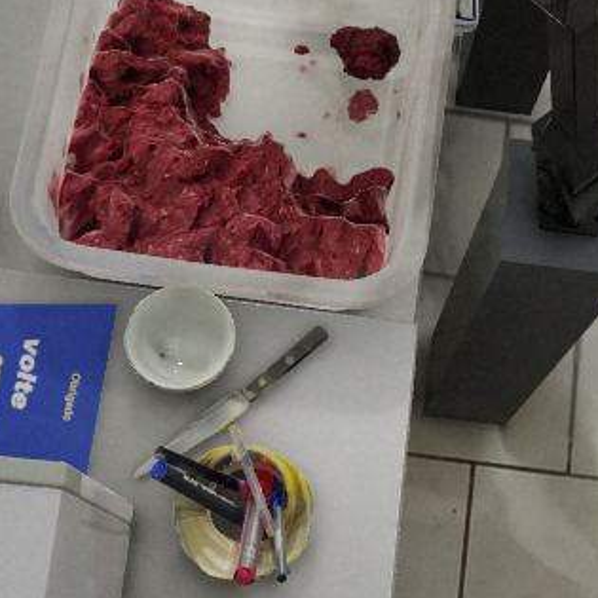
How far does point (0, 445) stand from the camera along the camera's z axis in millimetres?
1249

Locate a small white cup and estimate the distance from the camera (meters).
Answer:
[156, 333], 1.261 meters

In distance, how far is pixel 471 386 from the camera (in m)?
1.919

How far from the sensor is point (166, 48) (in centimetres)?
136.6

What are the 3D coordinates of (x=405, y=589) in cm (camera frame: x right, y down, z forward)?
(17.4, 47.4, 209.8)

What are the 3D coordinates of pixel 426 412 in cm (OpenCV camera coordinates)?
(21.3, 19.1, 214.9)

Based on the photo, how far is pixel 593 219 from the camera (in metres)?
1.336

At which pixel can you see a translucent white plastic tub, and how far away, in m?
[266, 14], 1.397 m

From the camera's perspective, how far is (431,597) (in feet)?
6.871

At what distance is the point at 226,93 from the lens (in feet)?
4.518

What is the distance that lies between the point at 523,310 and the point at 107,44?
559mm

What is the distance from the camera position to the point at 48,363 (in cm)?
127.0

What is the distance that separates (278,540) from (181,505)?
0.309 ft

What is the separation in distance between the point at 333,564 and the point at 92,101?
51.4 centimetres

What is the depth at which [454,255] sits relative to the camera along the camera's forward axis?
88.97 inches
